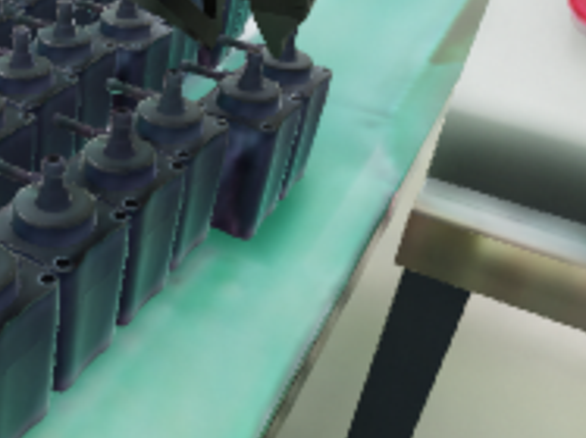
**Compared with the spot at pixel <271, 195>, is the spot at pixel <233, 4> closer to the camera? (Y/N)**
N

**If I drew a straight line from the spot at pixel <233, 4> to the spot at pixel <104, 26>, how long would it be? Use cm.**
15 cm

**How far back from the lens is the spot at pixel <123, 223>? Use cm.**
27 cm

**Which is more close to camera, the spot at pixel <104, 26> or the spot at pixel <252, 98>?**
the spot at pixel <252, 98>

**What distance is the spot at pixel <214, 104> from the camera at? Use cm.**
36 cm

